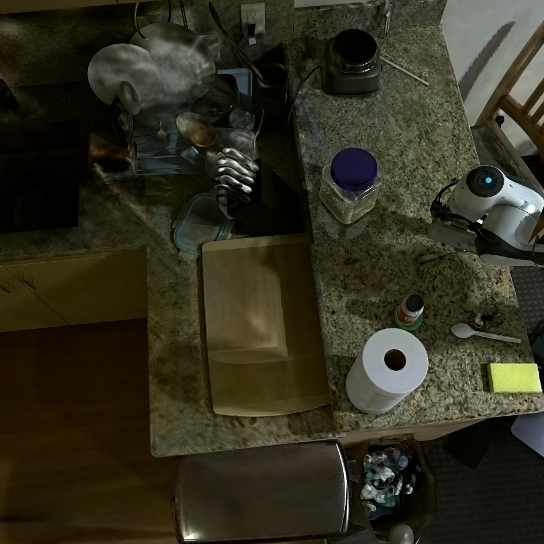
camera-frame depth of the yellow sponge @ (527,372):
1.40 meters
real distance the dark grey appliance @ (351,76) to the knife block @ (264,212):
0.48 meters
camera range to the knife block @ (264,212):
1.54 meters
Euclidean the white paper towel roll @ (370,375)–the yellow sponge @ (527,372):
0.50 meters
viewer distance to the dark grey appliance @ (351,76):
1.65 meters
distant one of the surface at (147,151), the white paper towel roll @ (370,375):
the surface at (147,151)
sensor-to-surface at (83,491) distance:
2.23 meters
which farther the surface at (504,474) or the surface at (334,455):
the surface at (504,474)
